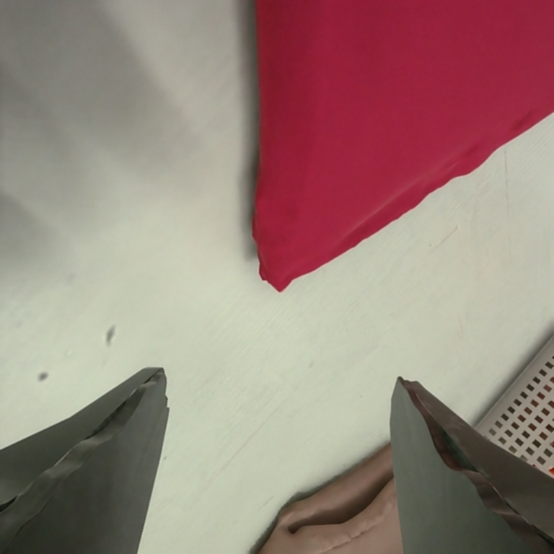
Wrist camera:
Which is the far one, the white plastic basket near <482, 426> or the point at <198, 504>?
The white plastic basket near <482, 426>.
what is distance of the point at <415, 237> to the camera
0.305m.
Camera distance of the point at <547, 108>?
0.260m.
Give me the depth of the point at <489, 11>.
0.185m.
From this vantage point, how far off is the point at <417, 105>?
0.187m.
